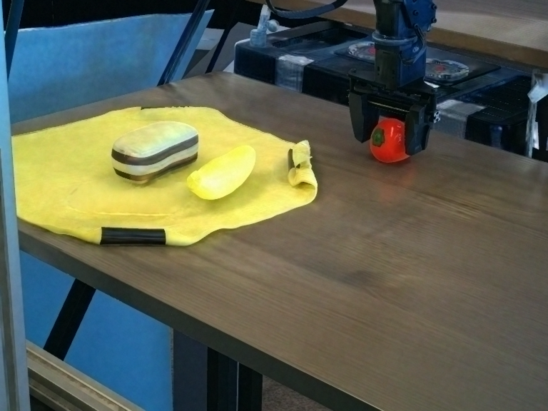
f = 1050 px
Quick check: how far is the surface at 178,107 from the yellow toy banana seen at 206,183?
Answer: 253 mm.
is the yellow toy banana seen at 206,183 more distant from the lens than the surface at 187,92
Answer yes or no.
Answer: No.
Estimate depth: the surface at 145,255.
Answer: 792 mm.
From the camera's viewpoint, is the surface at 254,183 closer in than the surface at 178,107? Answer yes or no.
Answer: Yes.
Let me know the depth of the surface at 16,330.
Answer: 482 mm.
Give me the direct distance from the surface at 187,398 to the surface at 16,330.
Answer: 1392 mm.
